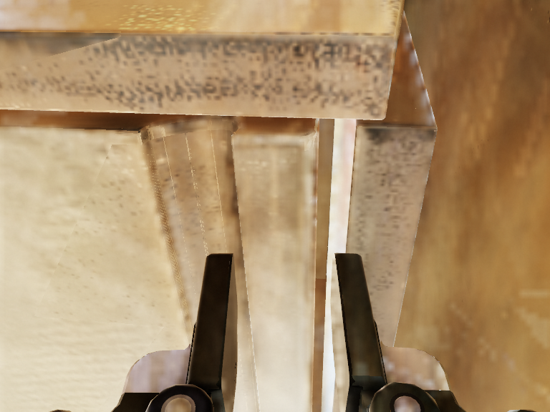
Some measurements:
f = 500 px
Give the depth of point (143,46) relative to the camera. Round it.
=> ~11 cm
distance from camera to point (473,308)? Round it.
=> ~55 cm
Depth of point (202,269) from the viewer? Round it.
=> ~16 cm
